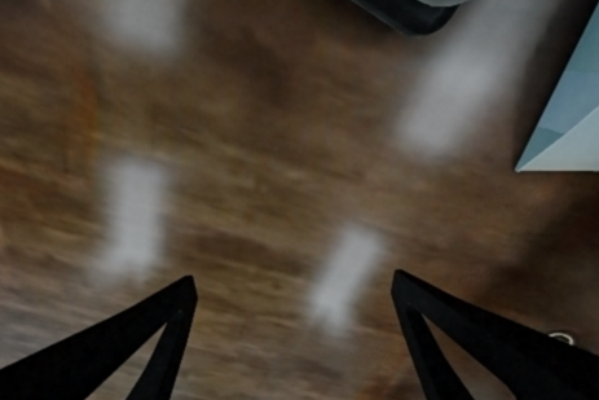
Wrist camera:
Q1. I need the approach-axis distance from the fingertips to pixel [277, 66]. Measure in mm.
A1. 302 mm.

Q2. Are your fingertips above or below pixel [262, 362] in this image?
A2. Above.

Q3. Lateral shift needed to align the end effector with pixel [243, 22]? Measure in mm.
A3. Left: 58 mm.

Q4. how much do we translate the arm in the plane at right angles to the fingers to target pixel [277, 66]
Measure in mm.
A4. Left: 17 mm / up: 110 mm.

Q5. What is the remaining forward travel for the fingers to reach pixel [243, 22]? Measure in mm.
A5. 301 mm.

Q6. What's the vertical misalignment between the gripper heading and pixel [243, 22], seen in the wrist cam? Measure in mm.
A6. Up: 159 mm.

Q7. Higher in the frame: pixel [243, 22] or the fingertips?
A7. Pixel [243, 22].

